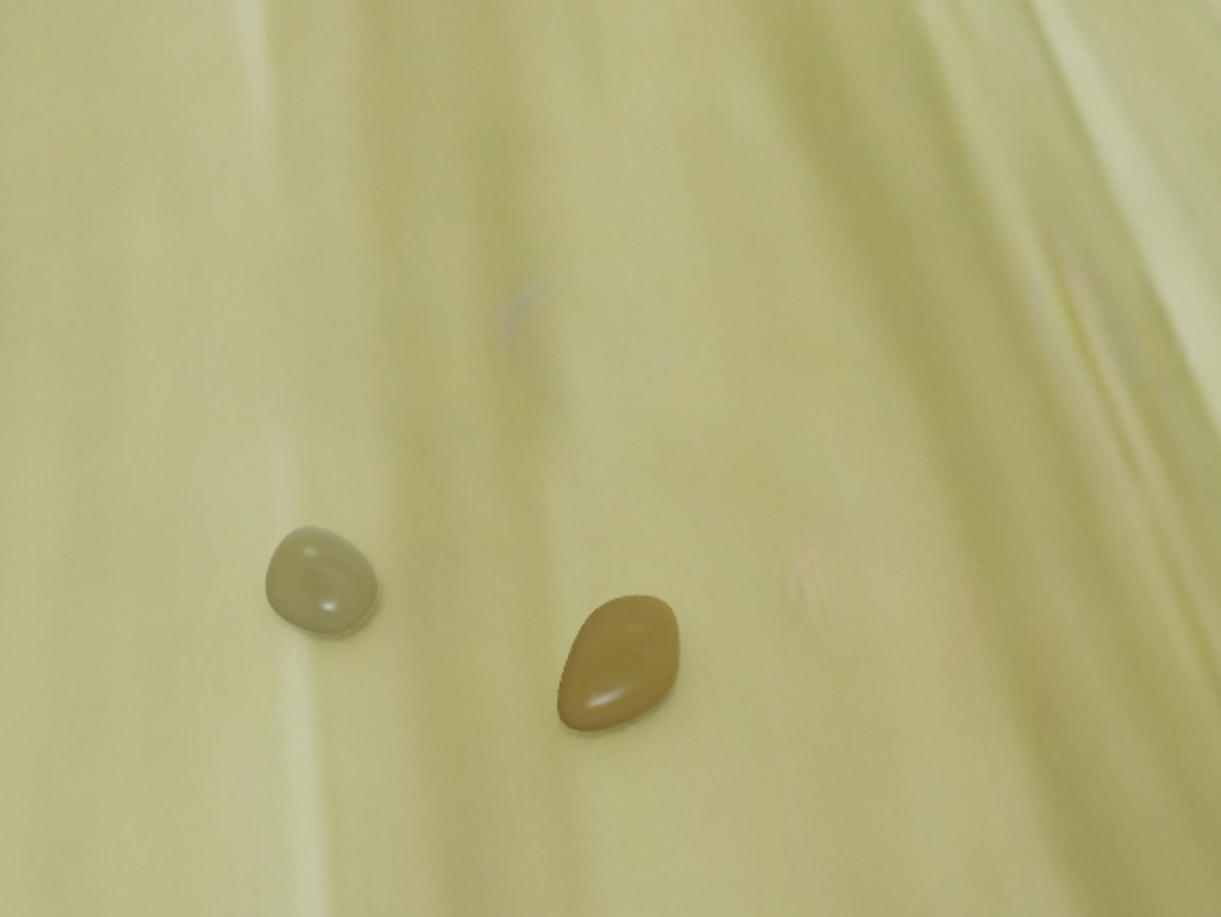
Operator: What is the depth value of the brown gemstone located at 603,686, in inches?
Robot: around 8.4 inches
Operator: Grasp planning: width of the brown gemstone located at 603,686, in inches?
Robot: around 0.6 inches
